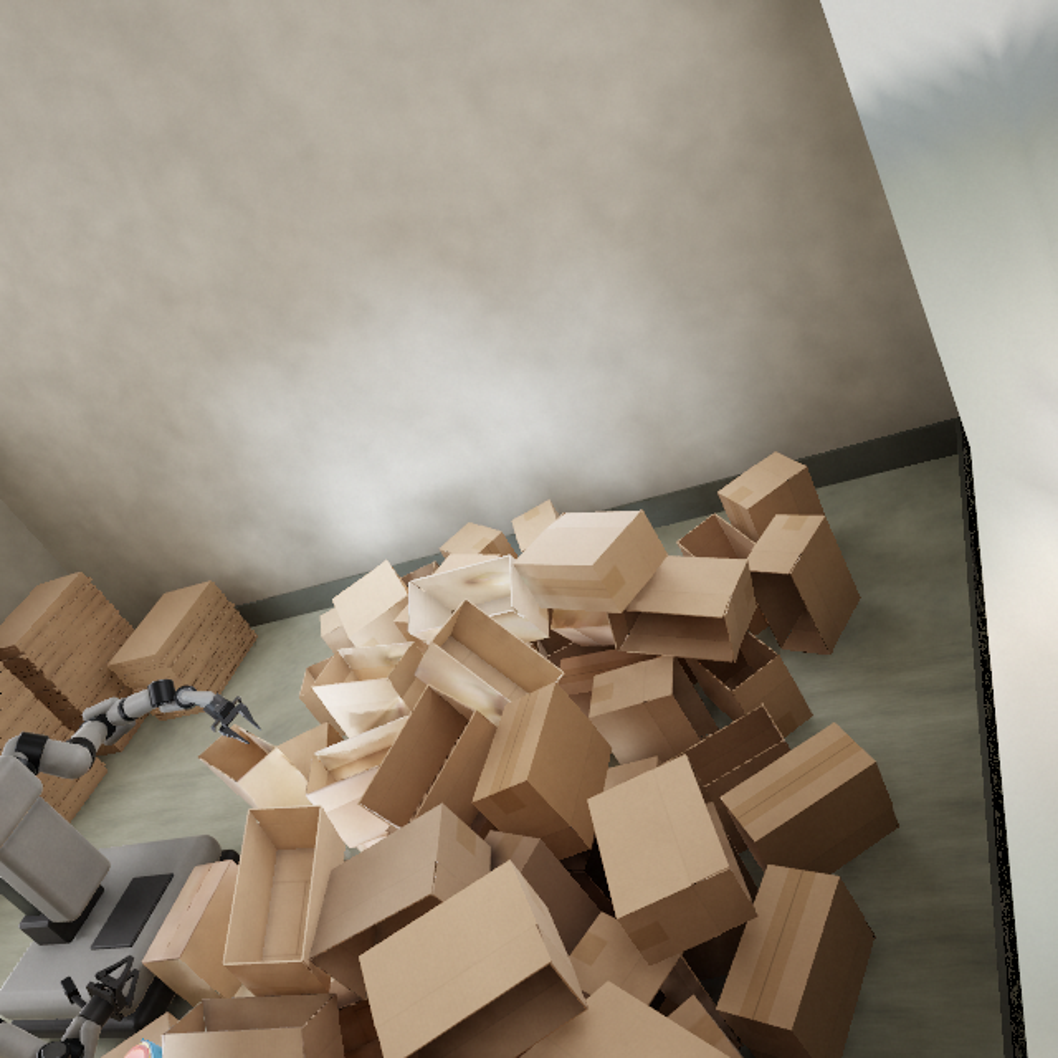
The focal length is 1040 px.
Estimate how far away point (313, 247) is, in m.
2.86
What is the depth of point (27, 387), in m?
3.49
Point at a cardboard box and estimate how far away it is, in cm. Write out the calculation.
Position in the image: (263, 951)
Opposite edges: (274, 995), (294, 806)
Size in pixels = sqrt((294 - 274)^2 + (995 - 806)^2) = 190 px
Real size: about 30.8 cm
Distance = focal length * real size / size in pixels = 1040 * 30.8 / 190 = 168.6 cm
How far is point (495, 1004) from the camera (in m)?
1.49
